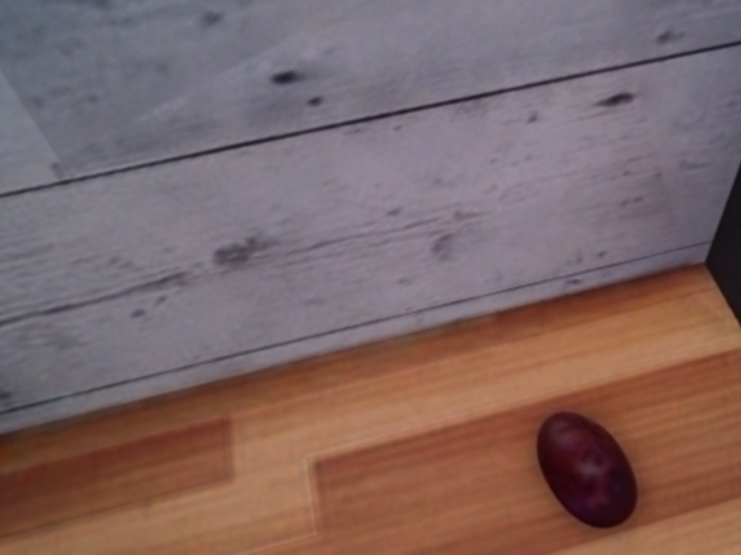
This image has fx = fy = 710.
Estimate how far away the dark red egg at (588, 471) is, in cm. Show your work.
Actual size ≈ 4.7 cm
Opposite edges: (550, 415), (622, 522)
Apparent size = sqrt((622 - 550)^2 + (522 - 415)^2) = 129 px
Depth = focal length * actual size / apparent size = 710 * 4.7 / 129 = 25.9 cm
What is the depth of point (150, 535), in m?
0.267
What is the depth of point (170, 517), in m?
0.271
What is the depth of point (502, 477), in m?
0.274
